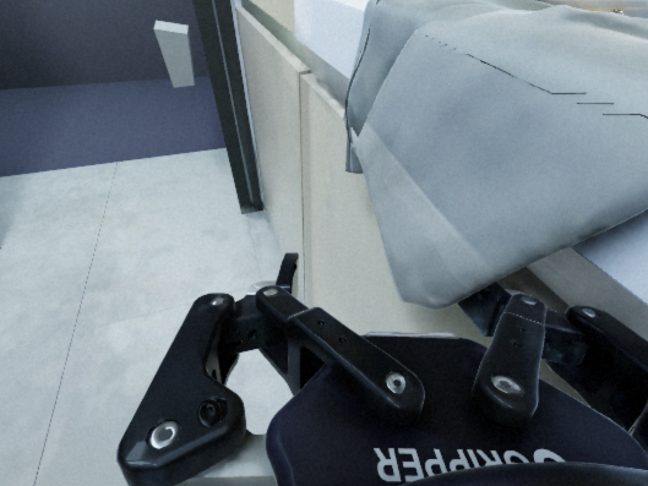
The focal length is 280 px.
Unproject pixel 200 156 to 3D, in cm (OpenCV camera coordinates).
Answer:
(-74.6, -52.2, 170.3)

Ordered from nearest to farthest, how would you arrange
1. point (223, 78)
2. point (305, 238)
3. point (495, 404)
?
point (495, 404) < point (305, 238) < point (223, 78)

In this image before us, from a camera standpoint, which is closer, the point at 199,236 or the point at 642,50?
the point at 642,50

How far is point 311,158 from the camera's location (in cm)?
42.7

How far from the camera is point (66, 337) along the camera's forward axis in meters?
0.894

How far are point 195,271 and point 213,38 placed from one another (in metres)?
0.788

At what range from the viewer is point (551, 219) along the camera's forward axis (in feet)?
0.293

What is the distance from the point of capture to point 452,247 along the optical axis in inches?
5.09

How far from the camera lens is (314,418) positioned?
0.211 ft

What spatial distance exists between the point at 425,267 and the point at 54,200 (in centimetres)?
184.2

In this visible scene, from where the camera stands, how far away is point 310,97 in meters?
0.370

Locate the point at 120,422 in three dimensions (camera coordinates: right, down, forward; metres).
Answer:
(-0.538, 0.480, 0.737)

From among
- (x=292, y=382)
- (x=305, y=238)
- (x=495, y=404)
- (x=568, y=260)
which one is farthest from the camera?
(x=305, y=238)

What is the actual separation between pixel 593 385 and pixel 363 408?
0.093 m

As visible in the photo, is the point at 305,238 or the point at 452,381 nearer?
the point at 452,381

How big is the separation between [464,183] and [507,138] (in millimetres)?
24

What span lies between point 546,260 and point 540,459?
0.120 meters

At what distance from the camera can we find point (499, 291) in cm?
12.0

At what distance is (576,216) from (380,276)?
21.1cm

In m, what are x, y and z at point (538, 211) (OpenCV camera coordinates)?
(0.071, -0.010, 0.092)

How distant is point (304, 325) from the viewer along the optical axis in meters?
0.083

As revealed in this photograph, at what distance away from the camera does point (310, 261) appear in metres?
0.606

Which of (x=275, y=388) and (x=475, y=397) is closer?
(x=475, y=397)
